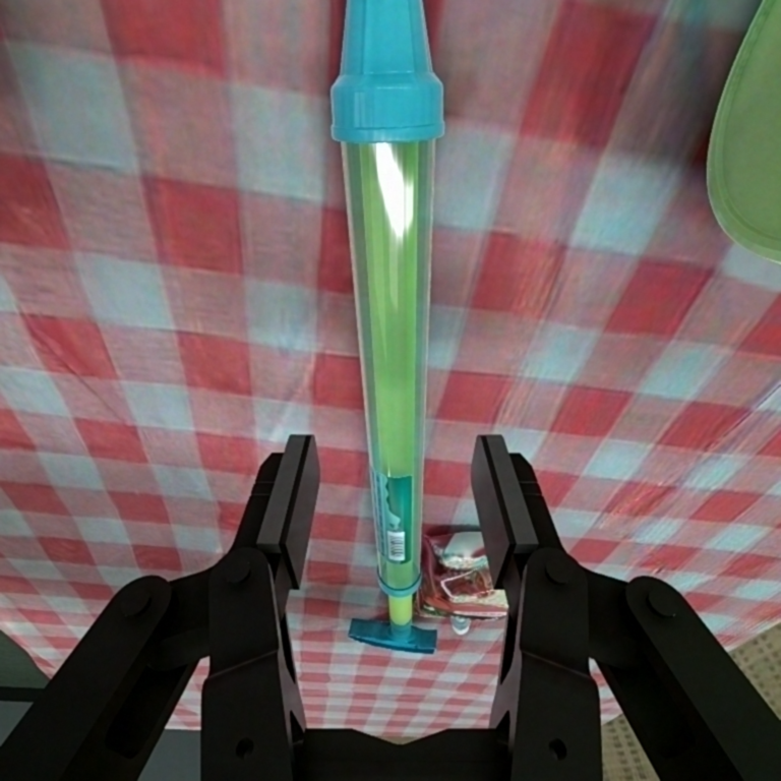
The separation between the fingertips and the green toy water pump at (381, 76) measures 0.102m.
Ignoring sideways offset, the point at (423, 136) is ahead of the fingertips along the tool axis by 0.040m.
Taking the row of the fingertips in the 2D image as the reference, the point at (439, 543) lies below it.
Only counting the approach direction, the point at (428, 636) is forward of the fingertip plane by 0.050m.
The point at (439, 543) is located 0.157m from the end effector's fingertips.
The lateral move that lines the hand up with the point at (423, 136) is 0.007m to the right.
